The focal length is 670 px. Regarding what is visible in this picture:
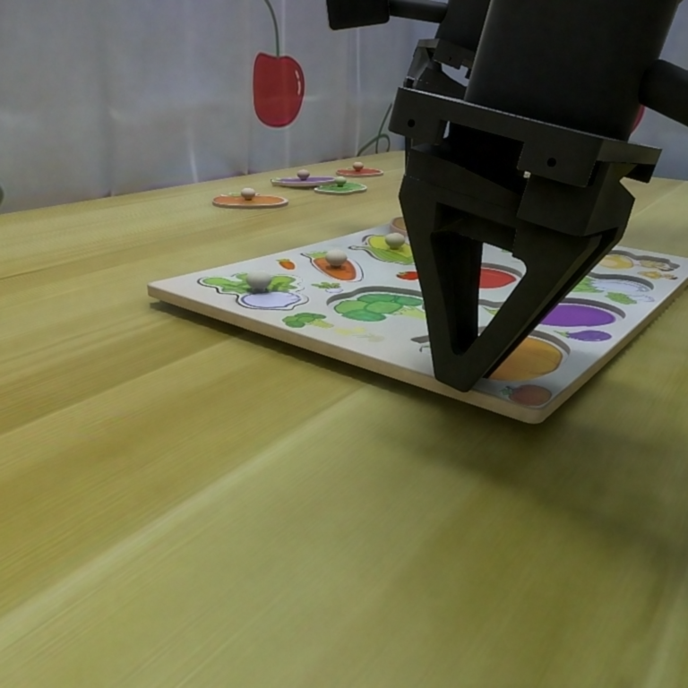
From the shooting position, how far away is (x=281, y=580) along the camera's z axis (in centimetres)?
18.0

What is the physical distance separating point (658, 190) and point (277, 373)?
25.79 inches

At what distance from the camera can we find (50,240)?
49.1 cm

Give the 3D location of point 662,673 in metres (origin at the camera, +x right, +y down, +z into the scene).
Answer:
(0.074, 0.076, 0.156)

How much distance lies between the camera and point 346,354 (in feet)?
0.961

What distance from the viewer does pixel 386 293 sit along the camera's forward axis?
0.386 m

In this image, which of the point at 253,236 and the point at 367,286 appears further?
the point at 253,236

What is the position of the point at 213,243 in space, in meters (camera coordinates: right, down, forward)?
(-0.096, -0.075, 0.499)

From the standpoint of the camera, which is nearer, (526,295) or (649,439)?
(526,295)

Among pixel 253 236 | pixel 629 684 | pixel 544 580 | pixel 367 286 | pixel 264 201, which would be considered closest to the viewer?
pixel 629 684

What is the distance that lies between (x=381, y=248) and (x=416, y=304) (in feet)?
0.360

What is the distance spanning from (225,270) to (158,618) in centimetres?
26.2

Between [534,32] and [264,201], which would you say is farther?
[264,201]

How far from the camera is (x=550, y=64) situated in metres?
0.200

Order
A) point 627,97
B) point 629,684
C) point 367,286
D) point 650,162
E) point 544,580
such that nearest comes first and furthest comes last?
point 629,684 → point 544,580 → point 627,97 → point 650,162 → point 367,286

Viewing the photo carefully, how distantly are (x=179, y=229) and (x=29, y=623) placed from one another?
40.6cm

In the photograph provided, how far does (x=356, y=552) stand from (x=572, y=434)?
109mm

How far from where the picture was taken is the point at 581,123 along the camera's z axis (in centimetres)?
20.5

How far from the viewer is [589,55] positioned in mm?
198

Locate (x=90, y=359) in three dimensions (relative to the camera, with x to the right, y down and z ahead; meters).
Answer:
(-0.114, 0.007, 0.304)

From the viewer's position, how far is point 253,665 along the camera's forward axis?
154 millimetres

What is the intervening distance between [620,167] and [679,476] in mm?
107

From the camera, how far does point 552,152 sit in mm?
183
